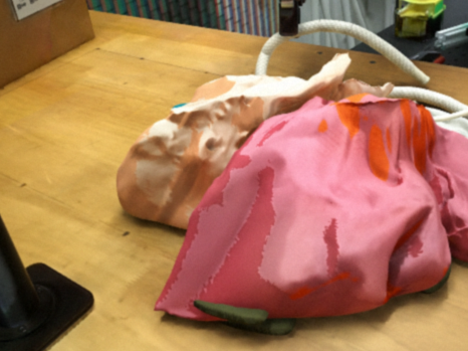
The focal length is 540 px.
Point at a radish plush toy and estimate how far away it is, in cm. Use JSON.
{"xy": [250, 321], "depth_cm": 34.9}
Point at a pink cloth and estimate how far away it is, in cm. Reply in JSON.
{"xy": [349, 246], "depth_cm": 34.0}
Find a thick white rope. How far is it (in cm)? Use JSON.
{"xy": [375, 42], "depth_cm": 60.9}
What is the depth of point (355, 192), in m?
0.35
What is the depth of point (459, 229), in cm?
38.4
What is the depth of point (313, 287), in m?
0.34
